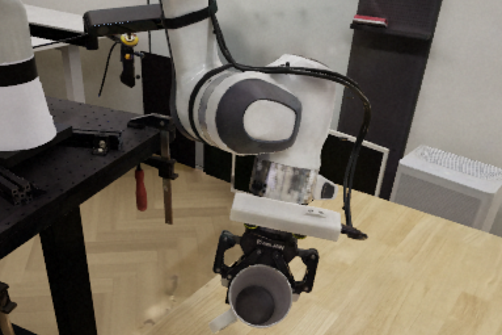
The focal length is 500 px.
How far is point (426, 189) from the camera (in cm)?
184.2
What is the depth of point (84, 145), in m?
0.96
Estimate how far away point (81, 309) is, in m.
1.04
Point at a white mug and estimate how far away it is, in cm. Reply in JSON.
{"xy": [248, 302], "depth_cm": 78.3}
